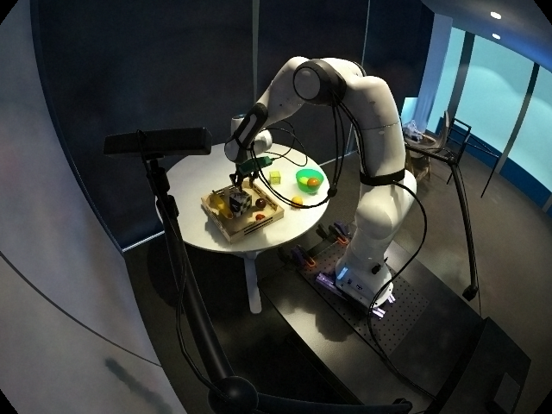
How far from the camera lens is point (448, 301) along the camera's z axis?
68.0 centimetres

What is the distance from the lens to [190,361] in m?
0.133

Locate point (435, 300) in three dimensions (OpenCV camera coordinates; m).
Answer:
(0.626, 0.368, 0.691)

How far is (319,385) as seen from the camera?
1.052 metres

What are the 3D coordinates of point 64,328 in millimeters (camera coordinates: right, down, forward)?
(-646, 370, 406)

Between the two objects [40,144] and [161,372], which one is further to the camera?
[161,372]

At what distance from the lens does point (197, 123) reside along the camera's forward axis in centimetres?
155.8

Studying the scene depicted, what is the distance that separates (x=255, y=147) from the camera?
746 millimetres

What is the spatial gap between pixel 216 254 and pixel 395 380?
60.61 inches

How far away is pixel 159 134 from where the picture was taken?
0.267 metres

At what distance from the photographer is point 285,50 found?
62.17 inches

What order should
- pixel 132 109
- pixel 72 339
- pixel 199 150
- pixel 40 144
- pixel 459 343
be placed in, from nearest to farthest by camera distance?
1. pixel 199 150
2. pixel 72 339
3. pixel 459 343
4. pixel 40 144
5. pixel 132 109

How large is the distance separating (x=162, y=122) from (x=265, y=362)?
1.713 metres

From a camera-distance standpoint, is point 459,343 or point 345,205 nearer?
point 459,343

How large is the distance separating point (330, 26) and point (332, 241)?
6.592 feet

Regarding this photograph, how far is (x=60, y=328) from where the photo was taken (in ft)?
1.274

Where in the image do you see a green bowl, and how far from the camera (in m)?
[321,178], 1.202 m

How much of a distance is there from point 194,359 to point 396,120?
155.4 centimetres
